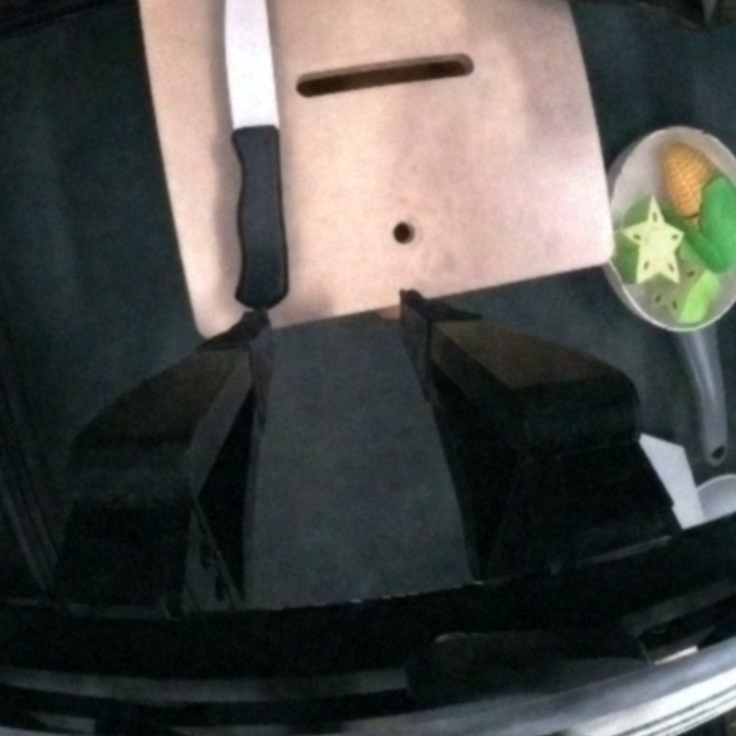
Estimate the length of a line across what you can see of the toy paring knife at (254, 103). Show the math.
Actual size ≈ 1.4 cm
Opposite edges: (231, 105), (277, 103)
Apparent size = √((277 - 231)² + (105 - 103)²) = 46 px
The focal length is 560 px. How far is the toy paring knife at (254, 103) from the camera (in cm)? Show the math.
Distance = focal length · actual size / apparent size = 560 · 1.4 / 46 = 17.0 cm
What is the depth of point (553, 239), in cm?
17.9
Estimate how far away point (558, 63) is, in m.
0.170
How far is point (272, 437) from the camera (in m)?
0.298
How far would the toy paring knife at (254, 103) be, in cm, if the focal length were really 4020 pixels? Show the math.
Distance = focal length · actual size / apparent size = 4020 · 1.4 / 46 = 122.3 cm
